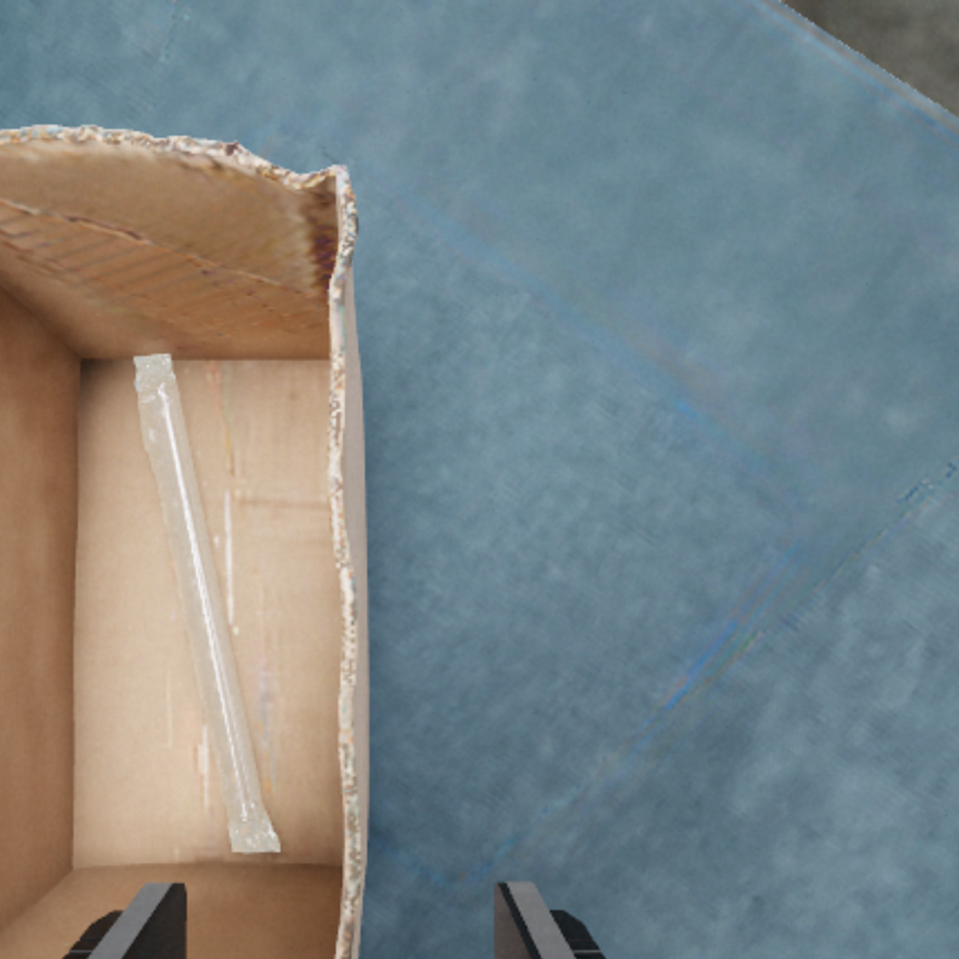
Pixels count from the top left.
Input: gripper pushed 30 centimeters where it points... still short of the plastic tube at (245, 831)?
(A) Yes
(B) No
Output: B
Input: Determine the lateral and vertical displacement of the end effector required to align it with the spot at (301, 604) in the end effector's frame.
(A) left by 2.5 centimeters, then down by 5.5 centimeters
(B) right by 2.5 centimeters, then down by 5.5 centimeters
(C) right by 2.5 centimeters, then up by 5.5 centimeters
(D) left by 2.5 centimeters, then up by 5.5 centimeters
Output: D
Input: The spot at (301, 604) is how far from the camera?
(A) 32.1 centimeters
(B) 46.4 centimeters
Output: A
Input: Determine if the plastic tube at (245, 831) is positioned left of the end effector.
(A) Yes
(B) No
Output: A
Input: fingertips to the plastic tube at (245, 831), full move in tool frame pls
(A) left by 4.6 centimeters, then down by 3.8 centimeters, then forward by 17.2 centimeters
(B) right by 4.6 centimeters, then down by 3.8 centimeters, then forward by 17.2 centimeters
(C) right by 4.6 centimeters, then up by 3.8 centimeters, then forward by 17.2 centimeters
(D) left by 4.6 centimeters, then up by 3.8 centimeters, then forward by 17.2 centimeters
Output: A
